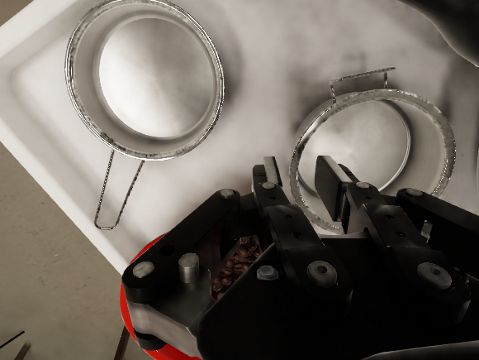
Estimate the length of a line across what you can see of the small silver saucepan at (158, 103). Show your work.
Real size ≈ 9.5 cm
Edge pixels: (81, 119), (224, 90)
Size in pixels = √((224 − 81)² + (119 − 90)²) = 146 px
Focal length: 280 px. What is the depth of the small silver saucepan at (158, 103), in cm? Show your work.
Depth = focal length × real size ÷ size in pixels = 280 × 9.5 ÷ 146 = 18.2 cm
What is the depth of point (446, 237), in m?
0.098
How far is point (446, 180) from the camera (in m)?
0.171
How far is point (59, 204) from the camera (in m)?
0.204
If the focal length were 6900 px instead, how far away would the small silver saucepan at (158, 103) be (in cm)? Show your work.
Depth = focal length × real size ÷ size in pixels = 6900 × 9.5 ÷ 146 = 449.0 cm
